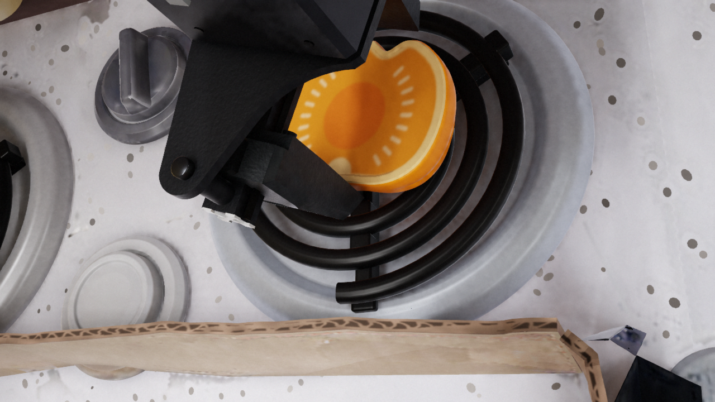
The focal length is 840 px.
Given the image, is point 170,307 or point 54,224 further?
point 54,224

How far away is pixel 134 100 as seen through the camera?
1.060 ft

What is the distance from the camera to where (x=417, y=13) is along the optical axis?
9.99 inches

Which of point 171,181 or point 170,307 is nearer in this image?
point 171,181

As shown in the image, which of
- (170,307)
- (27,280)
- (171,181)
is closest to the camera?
(171,181)

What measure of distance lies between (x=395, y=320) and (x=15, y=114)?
8.56 inches

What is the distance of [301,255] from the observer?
0.267 meters

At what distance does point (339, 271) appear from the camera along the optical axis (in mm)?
275

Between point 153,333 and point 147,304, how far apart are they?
45mm

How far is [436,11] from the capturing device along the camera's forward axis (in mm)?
296

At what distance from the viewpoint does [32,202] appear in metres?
0.333

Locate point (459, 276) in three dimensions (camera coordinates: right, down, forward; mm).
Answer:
(31, 23, 253)

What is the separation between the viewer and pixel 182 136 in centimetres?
19.4

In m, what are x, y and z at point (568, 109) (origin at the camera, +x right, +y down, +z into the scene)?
(0.066, -0.029, 0.261)

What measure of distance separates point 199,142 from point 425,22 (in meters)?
0.118

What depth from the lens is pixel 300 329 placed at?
230mm

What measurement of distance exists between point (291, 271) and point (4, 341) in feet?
0.310

